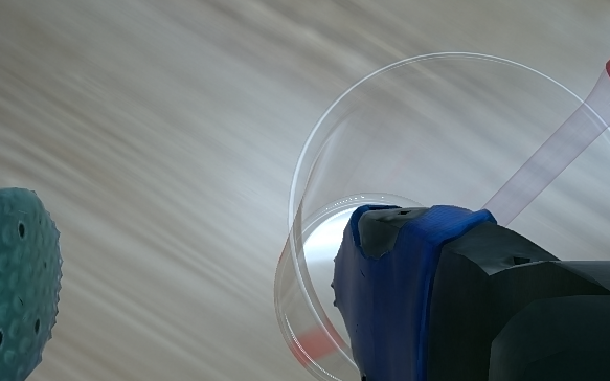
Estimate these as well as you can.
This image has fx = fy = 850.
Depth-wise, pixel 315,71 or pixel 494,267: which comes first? pixel 494,267
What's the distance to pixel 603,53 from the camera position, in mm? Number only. 297
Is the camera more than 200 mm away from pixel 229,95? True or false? true
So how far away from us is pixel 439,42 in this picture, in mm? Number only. 290
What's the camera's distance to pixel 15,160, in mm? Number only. 260
